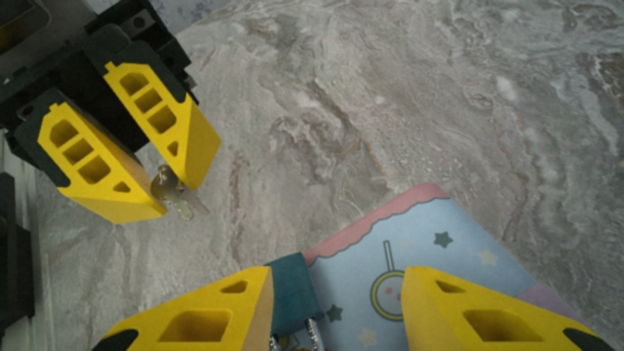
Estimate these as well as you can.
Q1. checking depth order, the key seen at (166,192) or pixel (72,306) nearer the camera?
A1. key seen at (166,192)

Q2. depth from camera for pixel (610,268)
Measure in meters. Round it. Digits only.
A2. 0.23

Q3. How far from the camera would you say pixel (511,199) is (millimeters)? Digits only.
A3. 270

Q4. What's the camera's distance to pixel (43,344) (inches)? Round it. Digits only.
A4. 12

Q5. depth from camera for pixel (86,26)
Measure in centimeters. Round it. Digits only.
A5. 18

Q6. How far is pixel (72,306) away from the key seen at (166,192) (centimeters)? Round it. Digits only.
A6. 25

